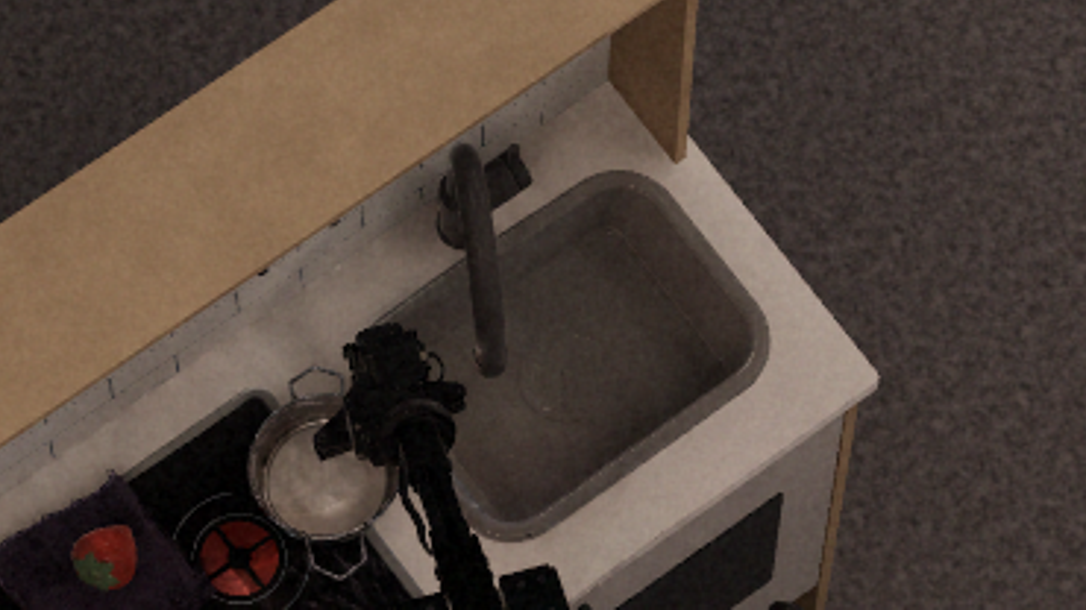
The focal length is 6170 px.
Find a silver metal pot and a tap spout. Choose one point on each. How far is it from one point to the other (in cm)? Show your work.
Silver metal pot: at (280, 464), depth ≈ 402.5 cm
Tap spout: at (476, 224), depth ≈ 390.7 cm
Offset in the image plane ≈ 20.9 cm
Depth offset = 402.5 - 390.7 = 11.8 cm
Distance = sqrt(offset in the image plane^2 + depth offset^2) = sqrt(20.9^2 + 11.8^2) = 24.0 cm
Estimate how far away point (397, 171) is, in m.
3.661
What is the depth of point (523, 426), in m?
4.123
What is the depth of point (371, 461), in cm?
398.4
